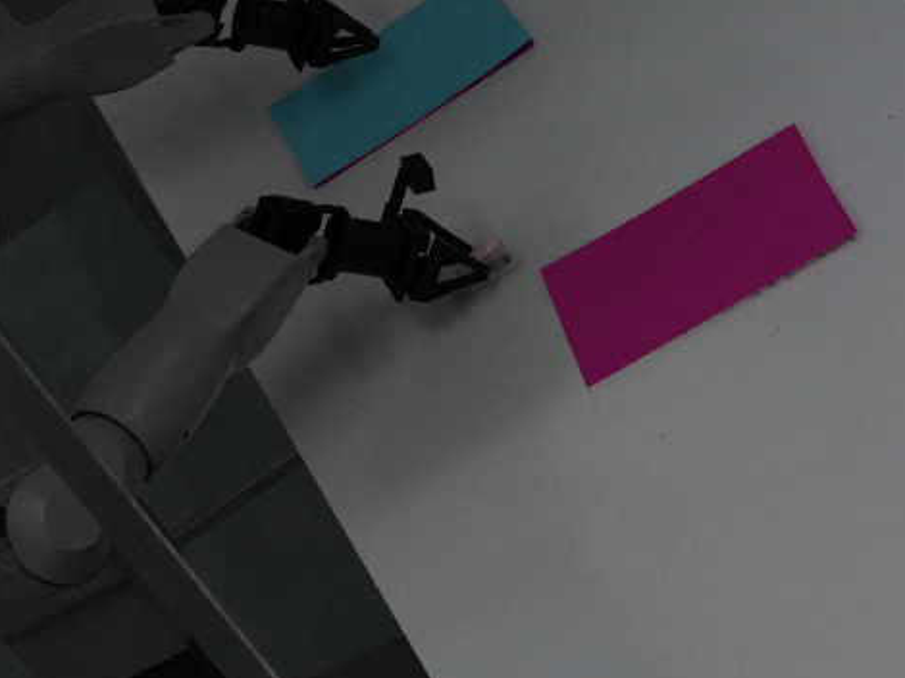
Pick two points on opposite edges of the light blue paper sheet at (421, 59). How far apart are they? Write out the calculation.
True size: about 30.2 cm
Edge pixels: (291, 148), (503, 4)
Size in the image = sqrt((503 - 291)^2 + (148 - 4)^2) = 256 px
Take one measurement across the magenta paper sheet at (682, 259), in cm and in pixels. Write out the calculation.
True size: about 30.3 cm
Edge pixels: (563, 329), (825, 178)
Size in the image = sqrt((825 - 563)^2 + (329 - 178)^2) = 302 px
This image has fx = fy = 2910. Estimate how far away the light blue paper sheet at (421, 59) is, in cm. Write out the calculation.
Depth = focal length * true size / size in the image = 2910 * 30.2 / 256 = 343.3 cm
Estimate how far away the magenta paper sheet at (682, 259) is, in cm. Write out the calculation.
Depth = focal length * true size / size in the image = 2910 * 30.3 / 302 = 292.0 cm
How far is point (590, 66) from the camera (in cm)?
326.1
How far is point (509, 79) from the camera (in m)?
3.318
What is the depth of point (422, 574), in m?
2.741
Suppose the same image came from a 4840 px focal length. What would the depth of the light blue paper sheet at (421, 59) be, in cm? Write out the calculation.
Depth = focal length * true size / size in the image = 4840 * 30.2 / 256 = 571.0 cm
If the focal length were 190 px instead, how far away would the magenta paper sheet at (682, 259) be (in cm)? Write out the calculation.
Depth = focal length * true size / size in the image = 190 * 30.3 / 302 = 19.1 cm
